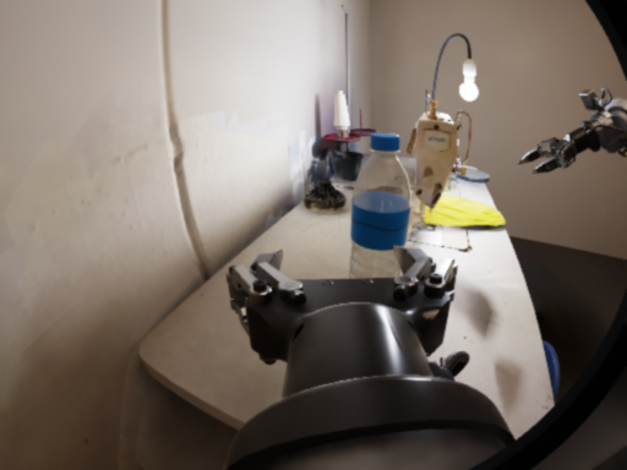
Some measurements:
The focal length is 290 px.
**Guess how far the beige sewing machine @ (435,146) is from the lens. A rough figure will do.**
Looks like 49 cm.

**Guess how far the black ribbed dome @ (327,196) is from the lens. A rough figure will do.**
Looks like 68 cm.

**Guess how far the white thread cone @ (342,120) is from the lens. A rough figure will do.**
Looks like 88 cm.

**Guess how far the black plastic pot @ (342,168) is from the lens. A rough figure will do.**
Looks like 87 cm.

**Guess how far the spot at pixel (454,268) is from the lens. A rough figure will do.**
Looks like 15 cm.

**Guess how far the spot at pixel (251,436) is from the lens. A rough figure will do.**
Looks like 4 cm.

